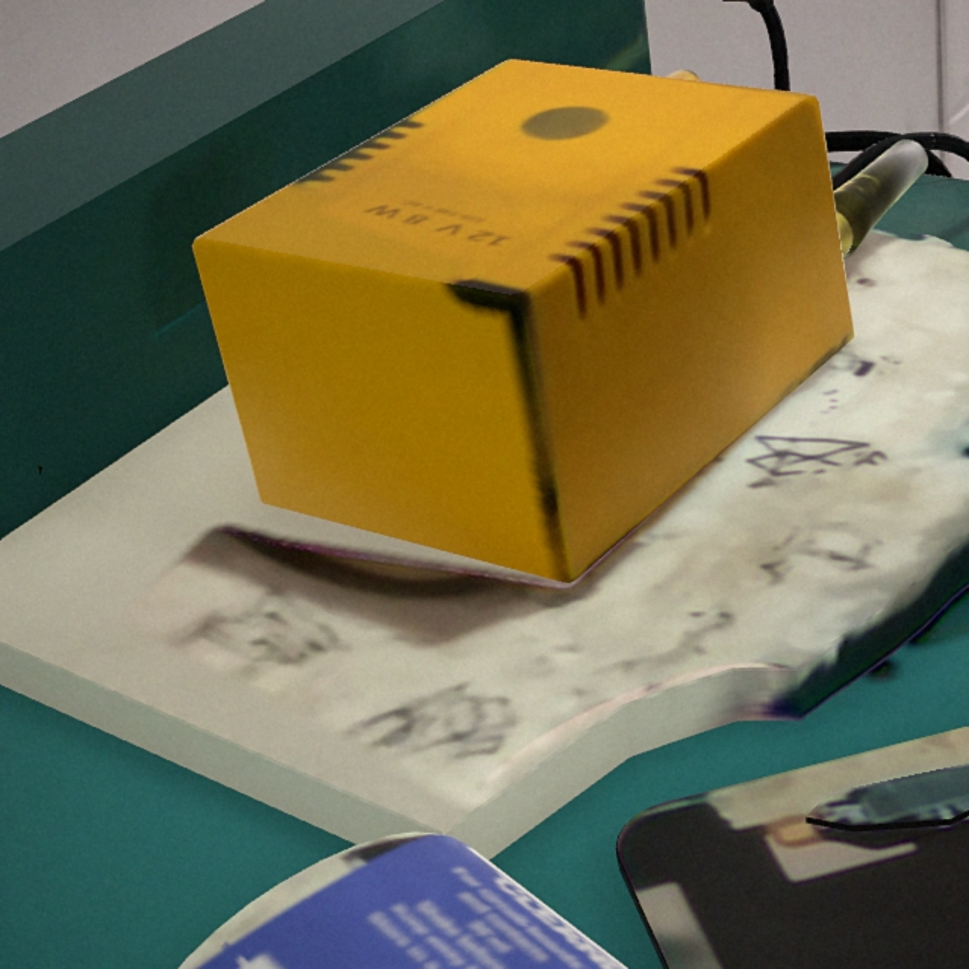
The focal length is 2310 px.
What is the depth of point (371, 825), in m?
0.294
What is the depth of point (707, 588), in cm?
32.4
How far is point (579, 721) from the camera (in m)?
0.301
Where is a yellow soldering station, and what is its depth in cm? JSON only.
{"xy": [573, 344], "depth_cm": 31.5}
